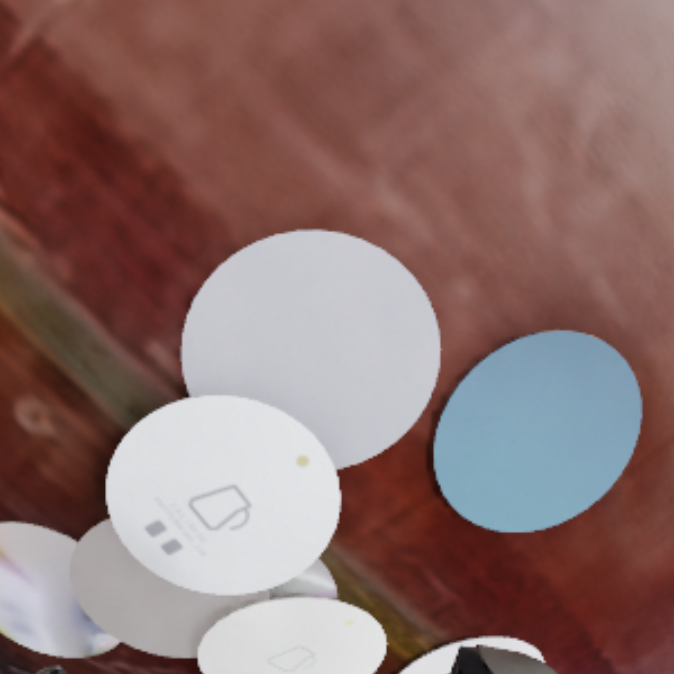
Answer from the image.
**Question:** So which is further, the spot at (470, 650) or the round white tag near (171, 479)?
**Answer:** My answer is the round white tag near (171, 479).

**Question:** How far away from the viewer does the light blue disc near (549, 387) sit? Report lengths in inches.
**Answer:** Maybe 4.9 inches.

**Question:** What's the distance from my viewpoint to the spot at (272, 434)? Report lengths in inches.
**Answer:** It's about 4.7 inches away.

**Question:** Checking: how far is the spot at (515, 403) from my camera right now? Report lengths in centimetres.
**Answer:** Close to 12.5 centimetres.

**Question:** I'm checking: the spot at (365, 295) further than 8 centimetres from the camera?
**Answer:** yes

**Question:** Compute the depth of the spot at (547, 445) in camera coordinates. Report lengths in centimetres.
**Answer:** Estimated at 12.9 centimetres.

